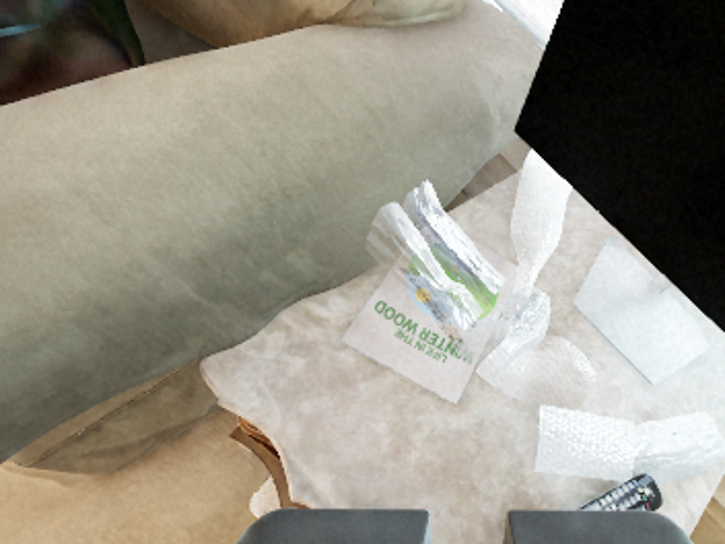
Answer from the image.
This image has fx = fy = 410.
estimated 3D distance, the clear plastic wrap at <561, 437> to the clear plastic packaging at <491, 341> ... 152 millimeters
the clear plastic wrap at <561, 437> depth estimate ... 419 millimeters
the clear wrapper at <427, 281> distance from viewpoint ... 475 millimeters
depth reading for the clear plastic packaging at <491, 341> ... 422 millimeters
